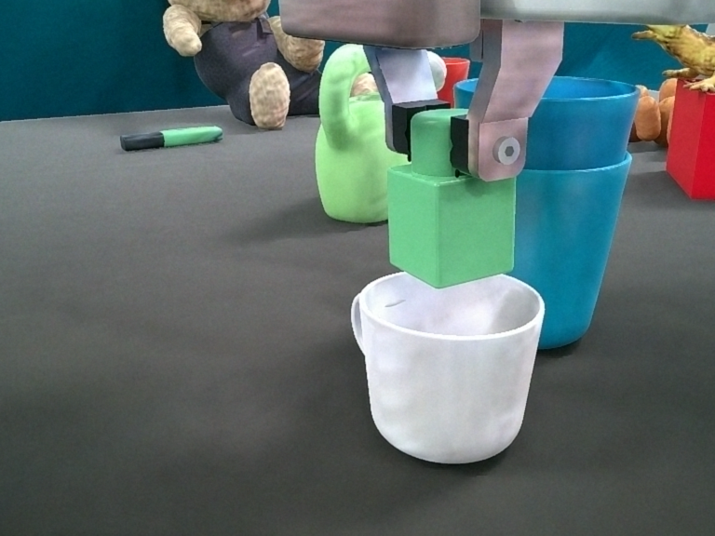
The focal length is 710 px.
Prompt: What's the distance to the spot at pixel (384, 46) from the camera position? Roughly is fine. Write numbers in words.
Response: eighteen centimetres

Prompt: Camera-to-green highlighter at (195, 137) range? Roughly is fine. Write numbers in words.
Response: seventy-seven centimetres

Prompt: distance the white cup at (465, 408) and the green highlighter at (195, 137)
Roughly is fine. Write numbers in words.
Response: sixty-one centimetres

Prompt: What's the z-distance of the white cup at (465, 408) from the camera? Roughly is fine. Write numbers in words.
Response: twenty-three centimetres

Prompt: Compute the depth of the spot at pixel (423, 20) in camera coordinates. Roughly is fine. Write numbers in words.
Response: sixteen centimetres

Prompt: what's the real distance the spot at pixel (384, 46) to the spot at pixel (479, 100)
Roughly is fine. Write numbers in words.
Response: three centimetres

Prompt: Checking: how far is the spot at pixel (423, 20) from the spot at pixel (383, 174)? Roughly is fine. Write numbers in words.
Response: thirty-two centimetres

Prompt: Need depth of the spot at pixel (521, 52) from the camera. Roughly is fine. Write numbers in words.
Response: nineteen centimetres

